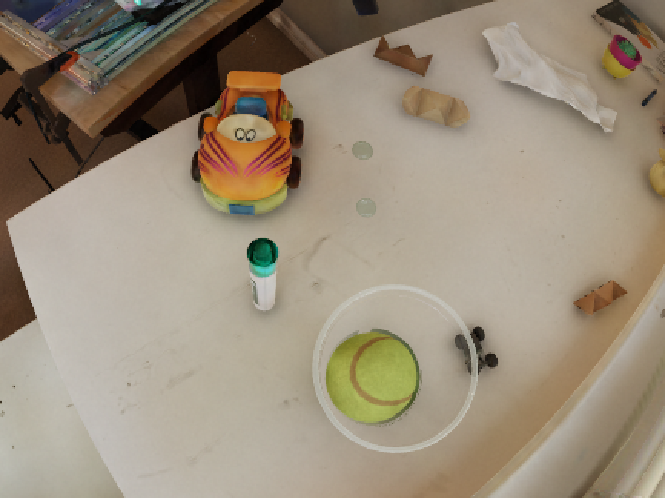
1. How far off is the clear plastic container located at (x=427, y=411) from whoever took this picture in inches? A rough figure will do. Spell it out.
ten inches
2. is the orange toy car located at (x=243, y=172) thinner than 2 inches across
no
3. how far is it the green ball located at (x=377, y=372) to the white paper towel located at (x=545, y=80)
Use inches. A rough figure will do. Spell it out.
seventeen inches
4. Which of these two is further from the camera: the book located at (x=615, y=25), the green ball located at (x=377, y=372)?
the book
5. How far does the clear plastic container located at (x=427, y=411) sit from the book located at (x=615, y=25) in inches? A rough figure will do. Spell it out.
thirty inches
